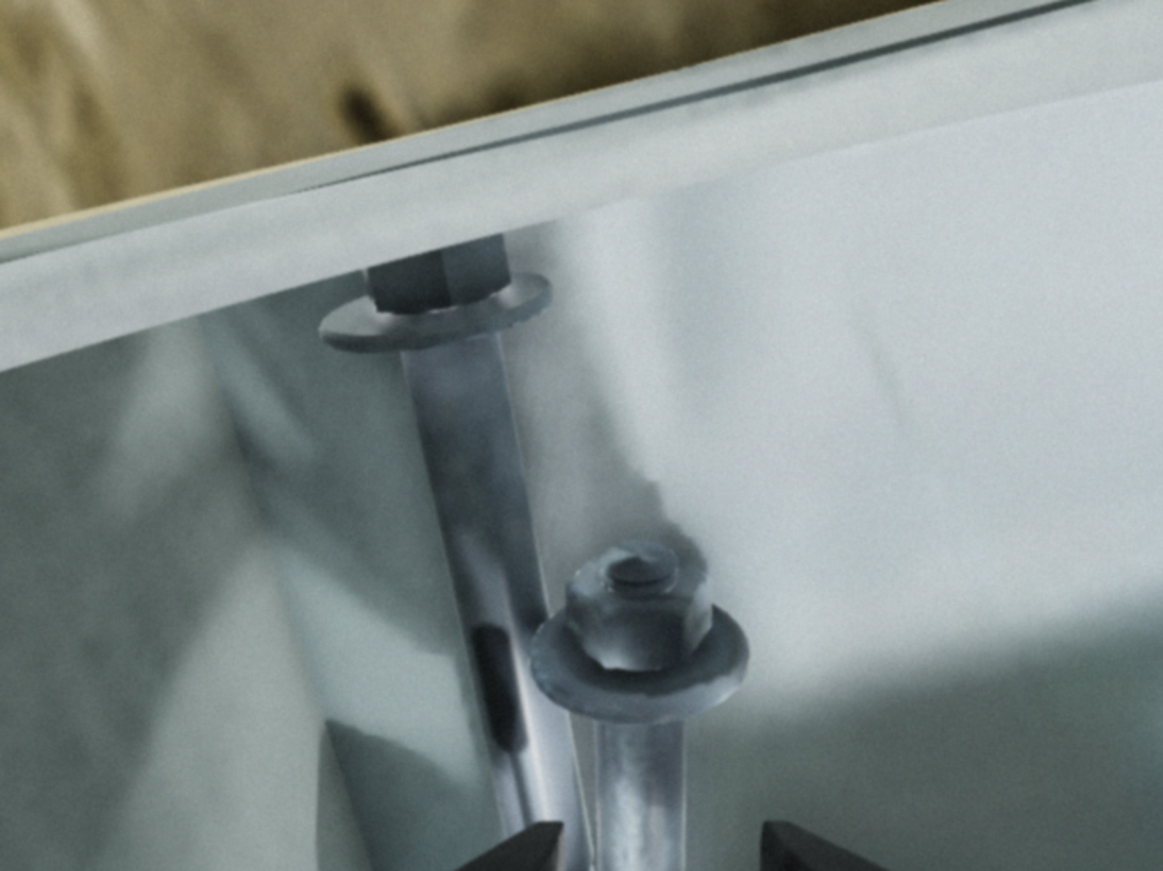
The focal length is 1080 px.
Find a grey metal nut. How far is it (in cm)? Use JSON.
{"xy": [642, 647], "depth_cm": 10.3}
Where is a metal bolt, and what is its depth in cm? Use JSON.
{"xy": [631, 562], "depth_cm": 10.5}
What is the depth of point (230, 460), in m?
0.122
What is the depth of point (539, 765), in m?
0.117
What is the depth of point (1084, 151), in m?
0.097
